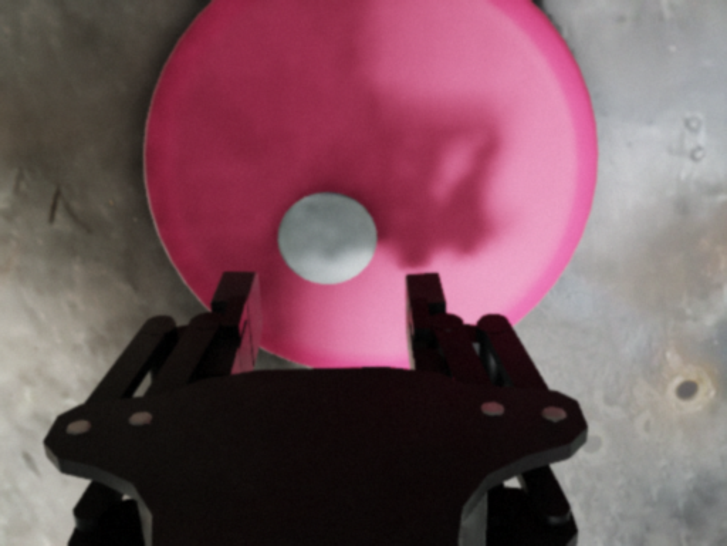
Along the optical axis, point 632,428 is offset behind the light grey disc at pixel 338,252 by 0.040 m.
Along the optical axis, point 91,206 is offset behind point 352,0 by 0.032 m.
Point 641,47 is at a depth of 0.222 m.
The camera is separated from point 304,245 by 0.233 m.
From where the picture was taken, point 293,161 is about 0.225 m away.
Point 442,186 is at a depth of 0.228 m.
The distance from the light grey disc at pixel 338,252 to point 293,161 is 0.028 m.
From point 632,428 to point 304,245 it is 0.126 m.
